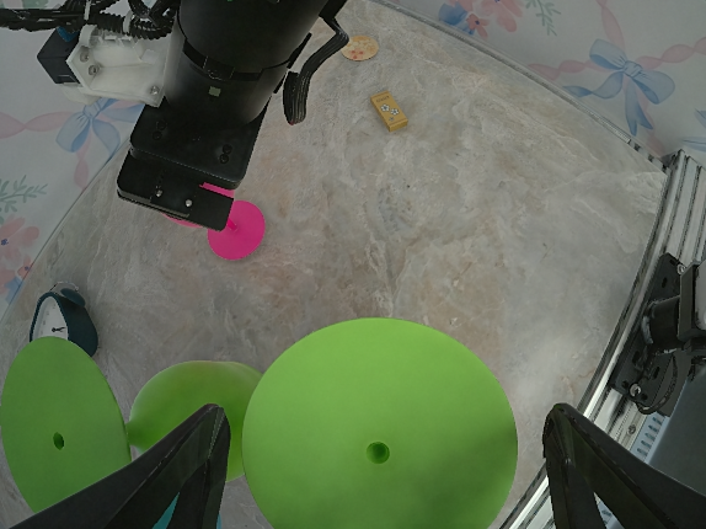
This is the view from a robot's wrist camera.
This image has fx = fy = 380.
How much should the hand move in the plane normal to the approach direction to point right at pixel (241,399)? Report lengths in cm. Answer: 8.0 to the left, 7.4 down
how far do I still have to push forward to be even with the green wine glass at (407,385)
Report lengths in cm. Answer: 0.9
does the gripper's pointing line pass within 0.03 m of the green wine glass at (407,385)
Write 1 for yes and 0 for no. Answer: 1
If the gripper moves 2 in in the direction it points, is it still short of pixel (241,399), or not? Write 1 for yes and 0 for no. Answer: 1
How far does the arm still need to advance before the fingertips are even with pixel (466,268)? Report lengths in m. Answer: 0.307
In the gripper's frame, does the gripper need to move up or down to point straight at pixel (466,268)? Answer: down
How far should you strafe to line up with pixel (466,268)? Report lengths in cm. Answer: 9.1 to the right
